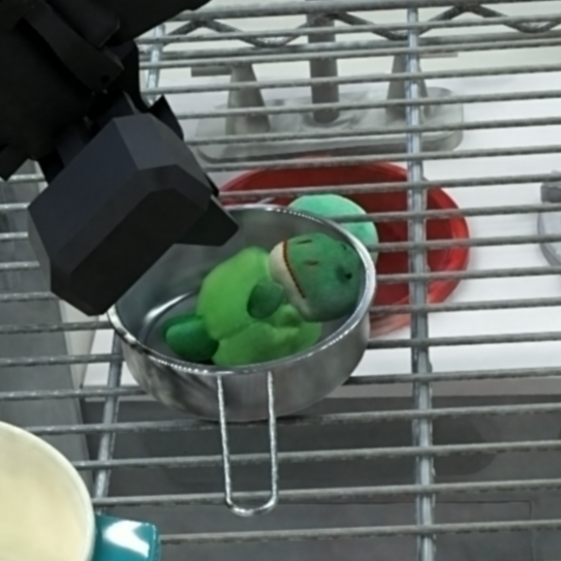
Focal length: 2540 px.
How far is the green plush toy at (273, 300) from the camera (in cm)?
95.9
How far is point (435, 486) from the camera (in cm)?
86.8
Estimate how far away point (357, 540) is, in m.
1.413
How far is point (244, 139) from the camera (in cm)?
105.4
